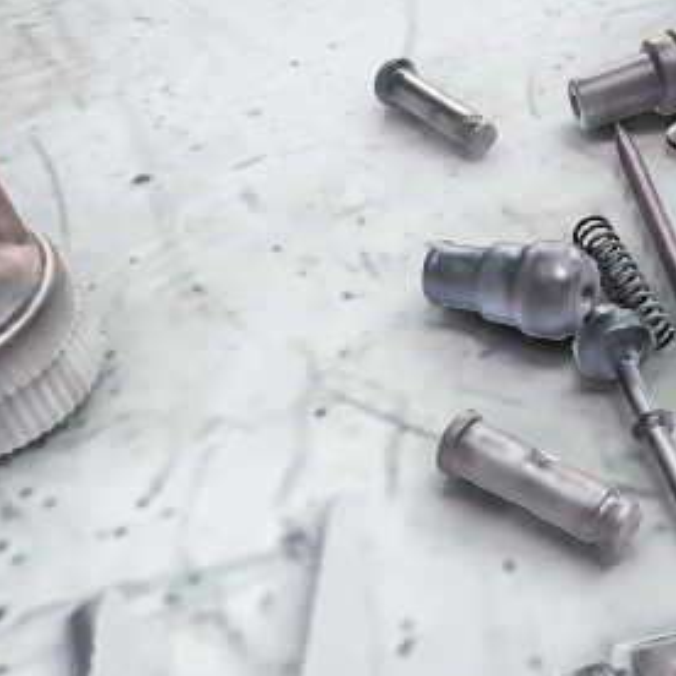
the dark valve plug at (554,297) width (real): 11 mm
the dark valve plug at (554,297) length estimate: 25 mm
